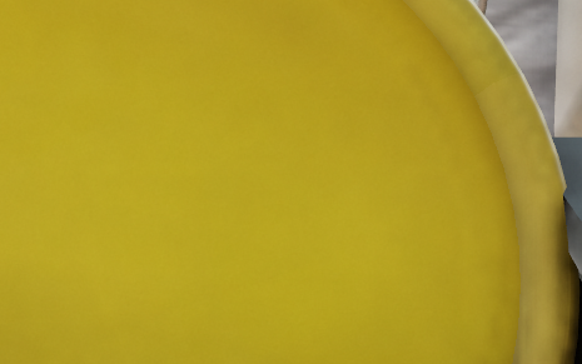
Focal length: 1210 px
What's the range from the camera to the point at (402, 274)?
3 inches.

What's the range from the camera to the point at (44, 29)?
3 inches.

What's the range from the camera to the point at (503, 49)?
3 inches.

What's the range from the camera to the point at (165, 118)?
3 inches.

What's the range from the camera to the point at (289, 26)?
3 inches.

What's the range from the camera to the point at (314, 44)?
3 inches.

